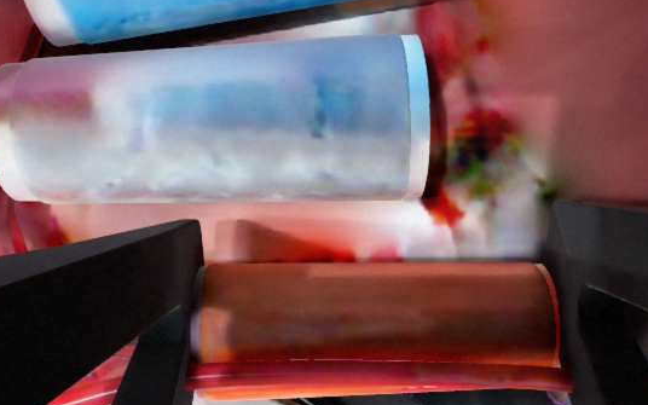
please estimate depth for the white thread spool @ (137, 100)

8.6 centimeters

Determine whether pixel (430, 404) or pixel (186, 289) is closer to the camera.

Pixel (186, 289)

Pixel (482, 295) — depth?

9.3 centimeters

Could you check if pixel (430, 258) is closer to the camera than 20 centimeters? Return a boolean.

True

Let me know the depth of pixel (443, 28).

10.6 centimeters

Estimate how far from the lens pixel (145, 70) is.

8.8 centimeters

Checking: how far is pixel (82, 16) from my camera right now?

9.0 centimeters

